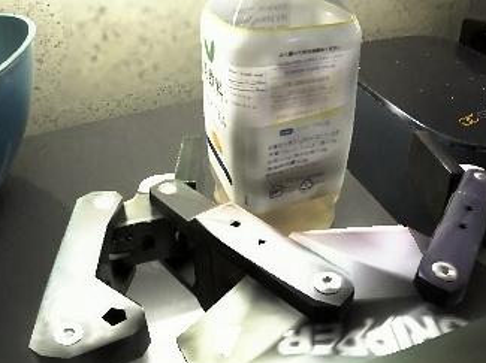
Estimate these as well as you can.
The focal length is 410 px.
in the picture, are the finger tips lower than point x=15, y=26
yes
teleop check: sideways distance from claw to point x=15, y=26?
left 8.9 in
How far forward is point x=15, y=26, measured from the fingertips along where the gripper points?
7.1 in
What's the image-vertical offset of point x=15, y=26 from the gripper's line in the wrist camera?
up 1.3 in
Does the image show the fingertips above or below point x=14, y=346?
above
